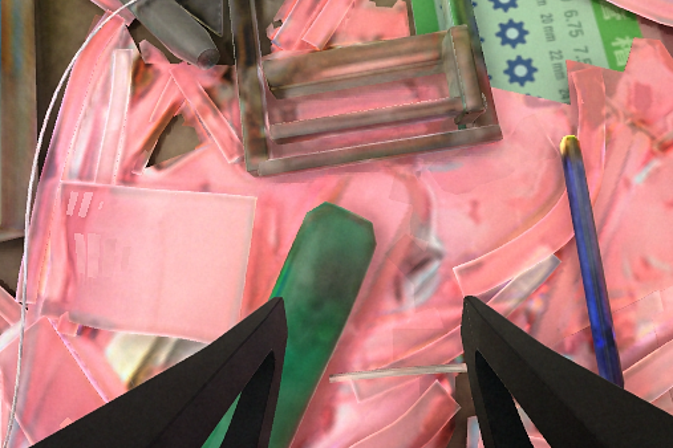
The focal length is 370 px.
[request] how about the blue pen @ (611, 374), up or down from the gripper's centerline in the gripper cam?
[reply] Down
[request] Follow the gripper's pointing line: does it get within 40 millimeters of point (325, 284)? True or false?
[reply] True
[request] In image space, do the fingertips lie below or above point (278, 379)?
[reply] Above
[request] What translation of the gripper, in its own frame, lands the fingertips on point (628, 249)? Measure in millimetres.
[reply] Right by 117 millimeters, down by 15 millimeters, forward by 63 millimeters
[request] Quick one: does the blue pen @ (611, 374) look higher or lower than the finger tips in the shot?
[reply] Lower
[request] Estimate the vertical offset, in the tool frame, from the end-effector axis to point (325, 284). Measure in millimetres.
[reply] Down by 16 millimeters
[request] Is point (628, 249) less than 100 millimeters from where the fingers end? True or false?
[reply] False
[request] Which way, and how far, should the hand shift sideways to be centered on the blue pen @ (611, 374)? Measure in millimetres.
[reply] Right by 97 millimeters
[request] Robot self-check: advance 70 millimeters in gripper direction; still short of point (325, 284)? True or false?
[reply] False
